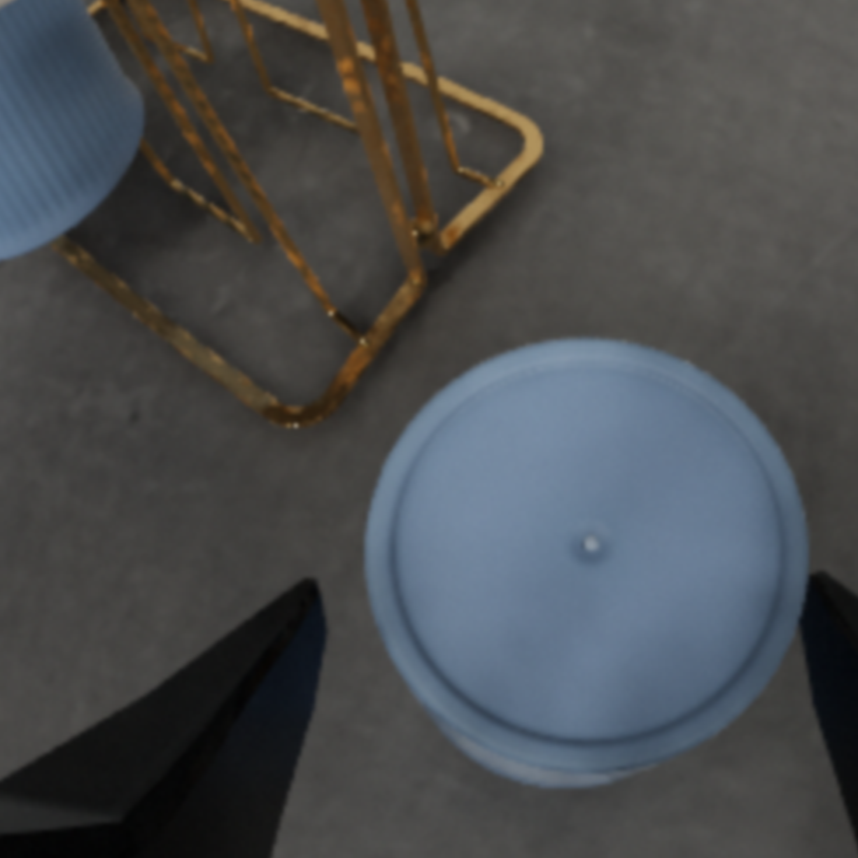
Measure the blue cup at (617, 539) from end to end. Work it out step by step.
Real size ≈ 5.6 cm
Edges: (389, 654), (784, 457)
Size in pixels = √((784 - 389)² + (654 - 457)²) = 441 px
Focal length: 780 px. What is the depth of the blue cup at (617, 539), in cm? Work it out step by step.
Distance from the camera = focal length × real size / size in pixels = 780 × 5.6 / 441 = 9.9 cm
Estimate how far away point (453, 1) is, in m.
0.28
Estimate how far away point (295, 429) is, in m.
0.22
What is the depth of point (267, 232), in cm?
24.0
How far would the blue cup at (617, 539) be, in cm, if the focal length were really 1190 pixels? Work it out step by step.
Distance from the camera = focal length × real size / size in pixels = 1190 × 5.6 / 441 = 15.1 cm
